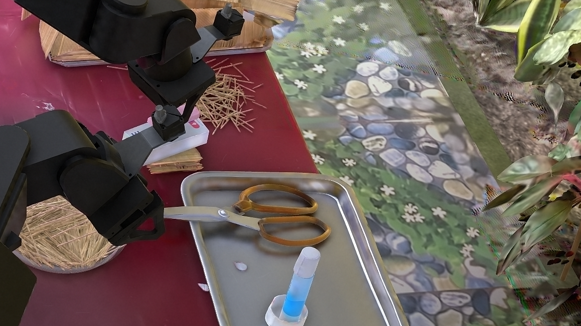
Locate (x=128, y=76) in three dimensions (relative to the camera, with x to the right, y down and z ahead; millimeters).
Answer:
(-203, -108, 2288)

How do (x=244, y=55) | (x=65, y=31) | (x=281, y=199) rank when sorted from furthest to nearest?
(x=244, y=55), (x=281, y=199), (x=65, y=31)

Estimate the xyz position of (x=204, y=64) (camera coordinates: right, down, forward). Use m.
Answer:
(-0.098, -0.113, 2.081)

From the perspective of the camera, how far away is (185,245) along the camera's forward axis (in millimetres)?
2080

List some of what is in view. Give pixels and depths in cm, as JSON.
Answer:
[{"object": "orange handled scissors", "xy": [179, 214], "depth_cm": 208.0}, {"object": "stick panel", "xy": [151, 169], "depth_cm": 216.1}, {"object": "blue glue bottle", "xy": [298, 285], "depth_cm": 197.2}]

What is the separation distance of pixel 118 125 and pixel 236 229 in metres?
0.21

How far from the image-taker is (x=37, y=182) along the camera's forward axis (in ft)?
5.71

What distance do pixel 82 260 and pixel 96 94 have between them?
0.31 m

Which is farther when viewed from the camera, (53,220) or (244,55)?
(244,55)

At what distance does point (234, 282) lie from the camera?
2.05 metres

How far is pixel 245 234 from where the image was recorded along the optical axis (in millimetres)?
2116

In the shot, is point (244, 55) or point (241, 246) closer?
point (241, 246)

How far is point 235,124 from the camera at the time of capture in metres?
2.26

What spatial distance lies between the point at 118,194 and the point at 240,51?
0.59 meters

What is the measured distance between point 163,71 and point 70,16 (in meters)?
0.13

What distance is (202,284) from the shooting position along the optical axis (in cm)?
203.6

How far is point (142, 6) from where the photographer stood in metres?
1.95

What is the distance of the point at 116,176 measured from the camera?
1785 millimetres
